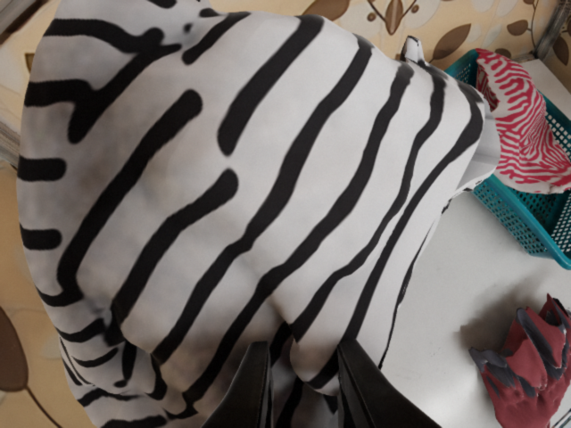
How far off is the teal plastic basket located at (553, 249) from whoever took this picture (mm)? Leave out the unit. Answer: 250
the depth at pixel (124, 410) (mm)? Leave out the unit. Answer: 86
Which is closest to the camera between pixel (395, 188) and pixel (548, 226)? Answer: pixel (395, 188)
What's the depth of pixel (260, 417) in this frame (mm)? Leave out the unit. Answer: 51
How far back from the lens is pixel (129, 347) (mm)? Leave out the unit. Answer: 89
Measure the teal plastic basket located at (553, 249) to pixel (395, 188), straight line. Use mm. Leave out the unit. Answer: 361
